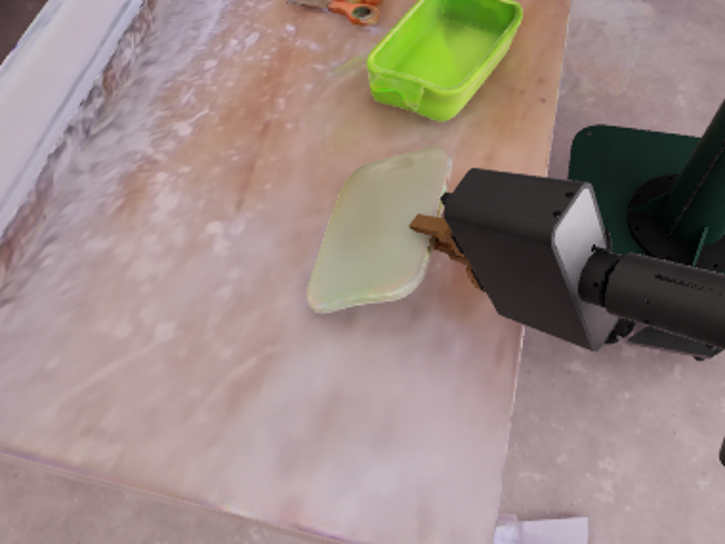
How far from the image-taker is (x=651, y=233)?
127.9 cm

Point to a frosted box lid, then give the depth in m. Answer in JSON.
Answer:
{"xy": [363, 239], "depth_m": 0.557}

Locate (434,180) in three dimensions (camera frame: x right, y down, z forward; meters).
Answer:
(0.062, -0.076, 0.559)

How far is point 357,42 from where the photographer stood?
0.77 meters

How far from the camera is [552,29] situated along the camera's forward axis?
76.9 cm

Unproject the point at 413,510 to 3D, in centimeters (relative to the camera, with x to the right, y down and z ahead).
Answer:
(3.8, 18.4, 45.8)

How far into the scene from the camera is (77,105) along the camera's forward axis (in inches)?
26.37

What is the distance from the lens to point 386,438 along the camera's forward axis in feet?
1.61

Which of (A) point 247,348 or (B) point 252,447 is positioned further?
(A) point 247,348

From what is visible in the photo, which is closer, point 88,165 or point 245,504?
point 245,504

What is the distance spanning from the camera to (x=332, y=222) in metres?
0.60

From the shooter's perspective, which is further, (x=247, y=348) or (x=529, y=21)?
(x=529, y=21)

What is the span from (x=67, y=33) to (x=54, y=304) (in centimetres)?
32.8

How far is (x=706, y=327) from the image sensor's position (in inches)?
14.09

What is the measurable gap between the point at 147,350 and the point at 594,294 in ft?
1.22

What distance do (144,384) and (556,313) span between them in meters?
0.34

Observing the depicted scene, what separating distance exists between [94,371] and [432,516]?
1.035ft

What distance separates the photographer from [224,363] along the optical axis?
53.6 centimetres

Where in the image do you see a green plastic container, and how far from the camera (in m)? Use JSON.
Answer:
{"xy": [418, 69], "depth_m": 0.736}

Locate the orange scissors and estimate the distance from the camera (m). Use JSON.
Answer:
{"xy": [367, 4], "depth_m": 0.795}
